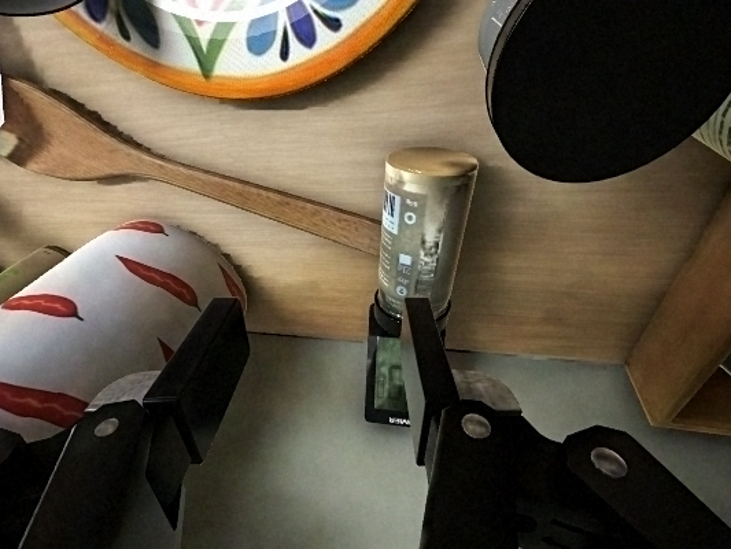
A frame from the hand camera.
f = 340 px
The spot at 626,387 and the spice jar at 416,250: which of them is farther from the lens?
spot at 626,387
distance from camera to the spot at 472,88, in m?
0.17
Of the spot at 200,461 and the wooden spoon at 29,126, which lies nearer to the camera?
spot at 200,461
